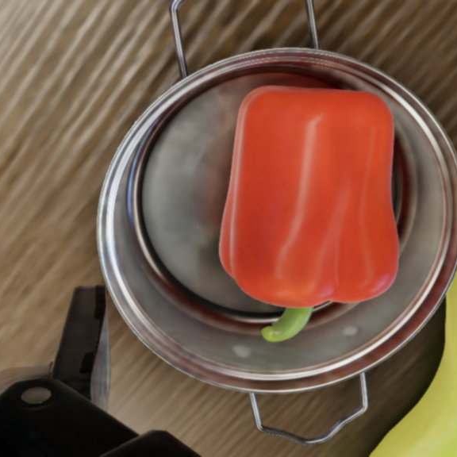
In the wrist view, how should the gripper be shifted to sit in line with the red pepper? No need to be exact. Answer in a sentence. Getting the TCP in line with the red pepper takes 1 cm to the right and 0 cm up.
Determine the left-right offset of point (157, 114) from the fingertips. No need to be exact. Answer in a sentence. For the fingers to line up with point (157, 114), the hand should shift 3 cm to the left.
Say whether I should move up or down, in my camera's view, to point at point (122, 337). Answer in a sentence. For the jaws to point directly at point (122, 337), the camera frame direction is down.
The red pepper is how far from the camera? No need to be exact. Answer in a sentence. The z-distance from the camera to the red pepper is 19 cm.
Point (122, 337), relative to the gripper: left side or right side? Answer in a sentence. The lateral correction needed for point (122, 337) is to the left.
